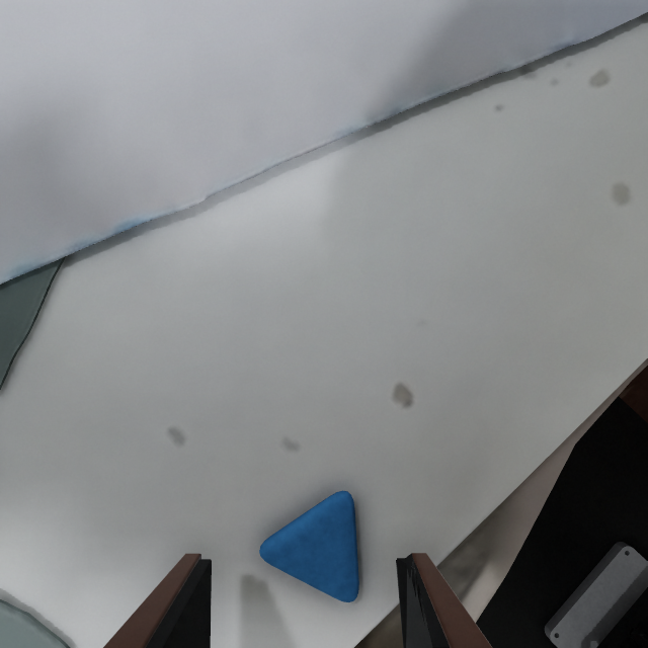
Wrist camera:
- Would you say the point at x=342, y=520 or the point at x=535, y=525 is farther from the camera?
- The point at x=535, y=525
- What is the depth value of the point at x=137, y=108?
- 0.149 m
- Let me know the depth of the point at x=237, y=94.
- 0.149 m
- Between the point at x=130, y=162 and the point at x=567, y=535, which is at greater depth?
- The point at x=567, y=535
